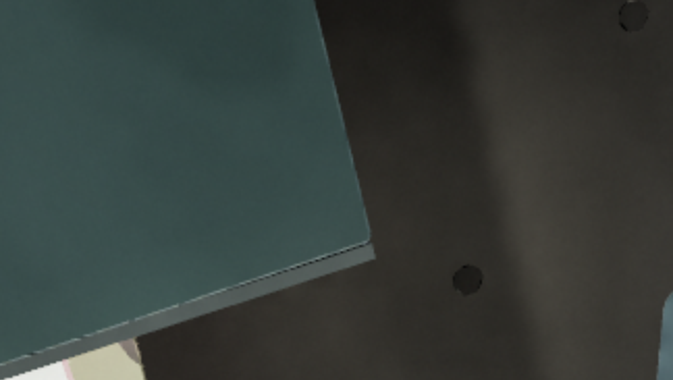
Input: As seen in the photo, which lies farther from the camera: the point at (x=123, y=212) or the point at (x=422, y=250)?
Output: point at (x=422, y=250)
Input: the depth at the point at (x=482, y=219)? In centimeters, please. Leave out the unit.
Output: 64.3
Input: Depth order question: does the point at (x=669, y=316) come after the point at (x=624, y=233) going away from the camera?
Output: No.
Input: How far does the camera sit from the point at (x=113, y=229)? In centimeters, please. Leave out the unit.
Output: 21.8
